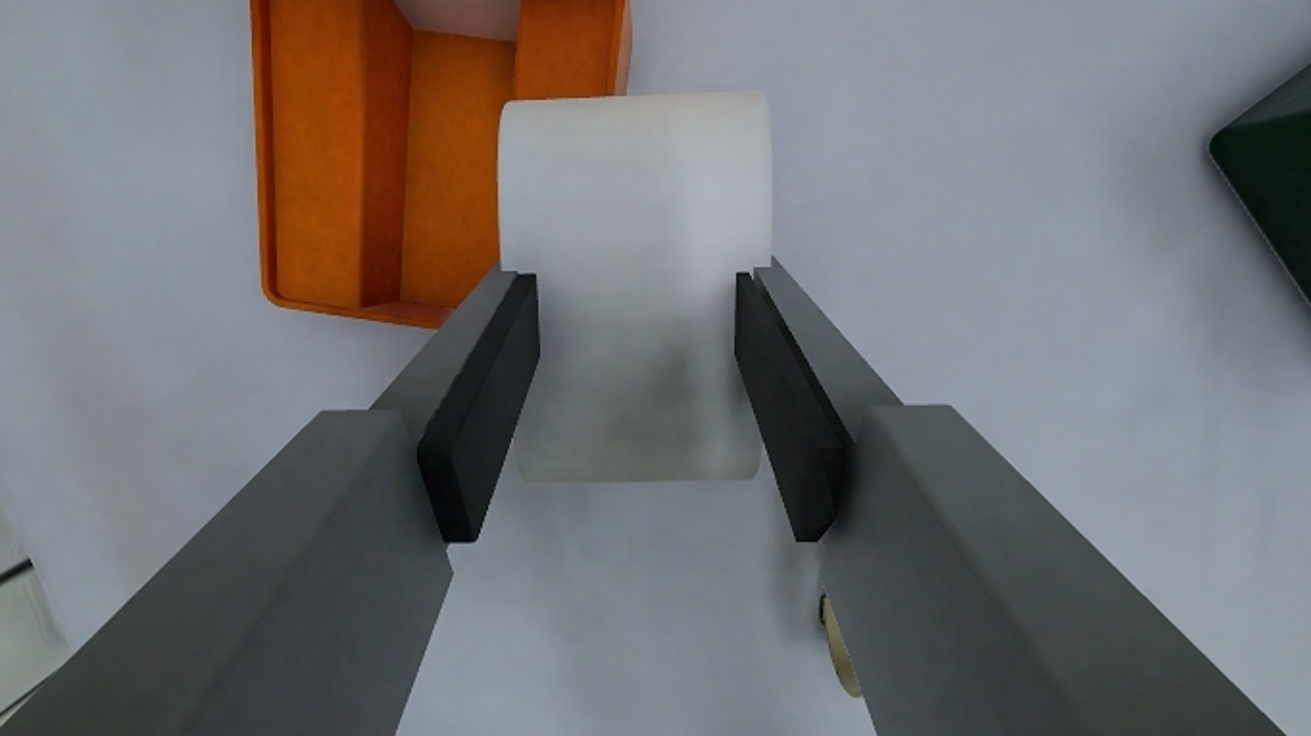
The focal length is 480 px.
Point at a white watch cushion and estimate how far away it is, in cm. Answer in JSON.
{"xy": [656, 327], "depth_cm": 7.6}
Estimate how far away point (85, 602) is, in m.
0.205
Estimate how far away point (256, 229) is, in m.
0.185
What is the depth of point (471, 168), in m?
0.165
